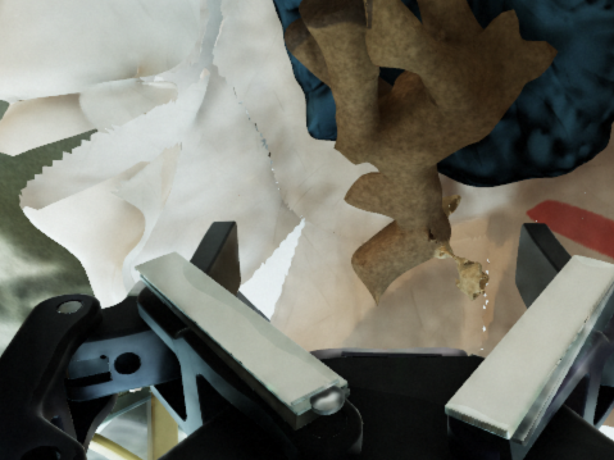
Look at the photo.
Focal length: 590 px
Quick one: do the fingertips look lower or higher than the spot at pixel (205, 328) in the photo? The fingertips are higher in the photo.
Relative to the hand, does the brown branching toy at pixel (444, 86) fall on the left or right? Hmm, right.
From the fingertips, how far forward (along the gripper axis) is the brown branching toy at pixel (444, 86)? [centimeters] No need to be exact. About 11 cm, forward only.
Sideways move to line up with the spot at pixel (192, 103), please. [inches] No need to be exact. It's 4 in to the left.
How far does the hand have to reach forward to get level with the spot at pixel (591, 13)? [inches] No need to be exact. That'd be 5 in.
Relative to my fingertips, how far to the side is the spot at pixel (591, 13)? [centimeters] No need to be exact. Close to 11 cm to the right.
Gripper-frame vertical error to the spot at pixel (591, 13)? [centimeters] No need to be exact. Go 6 cm up.
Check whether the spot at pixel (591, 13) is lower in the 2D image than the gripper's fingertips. No.
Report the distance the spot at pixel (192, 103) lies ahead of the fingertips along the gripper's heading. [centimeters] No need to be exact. 19 cm.
